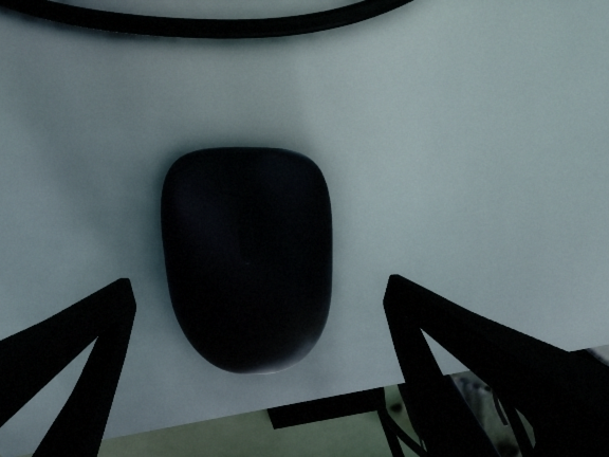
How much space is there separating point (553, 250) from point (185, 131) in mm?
175

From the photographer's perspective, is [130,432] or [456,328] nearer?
[456,328]

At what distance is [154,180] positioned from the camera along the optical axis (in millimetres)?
124

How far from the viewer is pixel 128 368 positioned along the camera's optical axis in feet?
0.541

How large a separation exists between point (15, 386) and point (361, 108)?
0.414 feet

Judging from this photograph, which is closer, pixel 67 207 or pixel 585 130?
pixel 67 207

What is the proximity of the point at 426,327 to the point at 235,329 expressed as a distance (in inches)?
2.69

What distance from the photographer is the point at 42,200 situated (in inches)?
4.72

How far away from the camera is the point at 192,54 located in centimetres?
10.8

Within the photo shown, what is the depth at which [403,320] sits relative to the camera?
0.109 meters

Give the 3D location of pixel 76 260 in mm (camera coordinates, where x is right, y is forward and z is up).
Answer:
(-102, 133, -14)

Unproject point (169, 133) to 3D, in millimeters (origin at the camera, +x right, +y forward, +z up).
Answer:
(-51, 117, 36)

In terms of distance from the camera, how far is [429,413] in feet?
0.312

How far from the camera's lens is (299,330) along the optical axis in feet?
0.425

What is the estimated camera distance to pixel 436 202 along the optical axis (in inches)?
5.82

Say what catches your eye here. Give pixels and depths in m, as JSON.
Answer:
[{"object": "black cable", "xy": [54, 12], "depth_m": 0.091}, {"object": "black computer mouse", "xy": [243, 215], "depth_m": 0.105}]

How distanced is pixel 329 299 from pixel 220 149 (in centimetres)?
7.4

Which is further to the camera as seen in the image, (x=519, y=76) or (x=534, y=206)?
(x=534, y=206)
